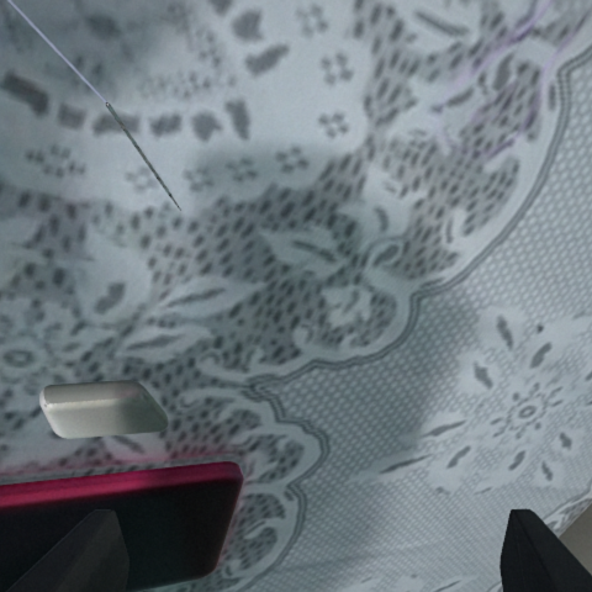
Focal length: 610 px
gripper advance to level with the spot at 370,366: 5.8 inches
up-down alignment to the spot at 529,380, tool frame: Down by 4.8 inches
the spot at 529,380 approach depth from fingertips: 7.3 inches
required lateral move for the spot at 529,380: Right
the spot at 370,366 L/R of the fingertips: Right
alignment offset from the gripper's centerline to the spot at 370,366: Right by 0.7 inches / down by 3.3 inches
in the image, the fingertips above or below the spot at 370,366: Below
